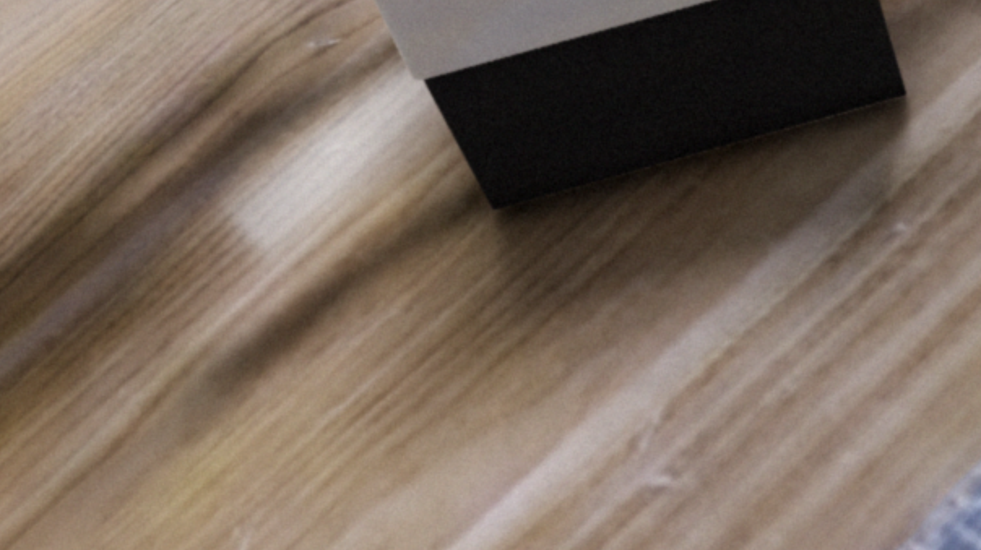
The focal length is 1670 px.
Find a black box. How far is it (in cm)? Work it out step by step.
Location: (554, 120)
Endpoints: (458, 145), (886, 25)
Apparent size = sqrt((886 - 458)**2 + (145 - 25)**2) = 445 px
Actual size ~ 11.3 cm
Depth = focal length * actual size / apparent size = 1670 * 11.3 / 445 = 42.4 cm
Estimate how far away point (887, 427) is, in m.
0.367
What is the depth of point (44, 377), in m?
0.503
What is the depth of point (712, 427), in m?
0.387
